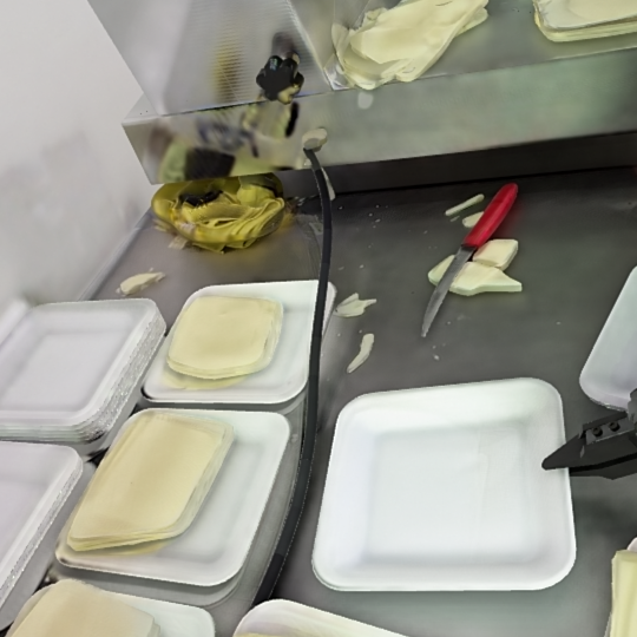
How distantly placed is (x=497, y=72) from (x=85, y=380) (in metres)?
0.430

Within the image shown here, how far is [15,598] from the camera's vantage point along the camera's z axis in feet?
1.660

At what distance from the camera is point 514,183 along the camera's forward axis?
737mm

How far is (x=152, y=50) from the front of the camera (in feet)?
2.317

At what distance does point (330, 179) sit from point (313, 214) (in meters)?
0.066

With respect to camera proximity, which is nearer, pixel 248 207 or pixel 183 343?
pixel 183 343

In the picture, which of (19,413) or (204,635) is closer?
(204,635)

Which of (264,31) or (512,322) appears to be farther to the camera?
(264,31)

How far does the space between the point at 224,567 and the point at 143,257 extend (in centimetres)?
43.0

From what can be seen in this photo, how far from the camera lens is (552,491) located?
440mm

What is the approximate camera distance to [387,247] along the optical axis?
710mm

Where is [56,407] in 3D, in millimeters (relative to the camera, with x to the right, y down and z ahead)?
(-216, 73, 614)

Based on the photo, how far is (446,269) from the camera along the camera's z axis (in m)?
0.648

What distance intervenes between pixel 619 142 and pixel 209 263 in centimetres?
42.0

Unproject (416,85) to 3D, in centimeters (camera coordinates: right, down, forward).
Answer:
(8.5, -20.2, 66.2)

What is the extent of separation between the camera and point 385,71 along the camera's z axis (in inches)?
26.22

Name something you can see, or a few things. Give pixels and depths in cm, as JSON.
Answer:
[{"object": "white foam tray", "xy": [460, 497], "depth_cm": 47.1}, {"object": "cheese portion", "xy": [158, 454], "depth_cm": 54.5}, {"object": "square cheese scrap", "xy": [507, 250], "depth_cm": 64.7}, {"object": "empty foam tray", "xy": [72, 339], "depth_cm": 68.2}]

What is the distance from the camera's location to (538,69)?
628mm
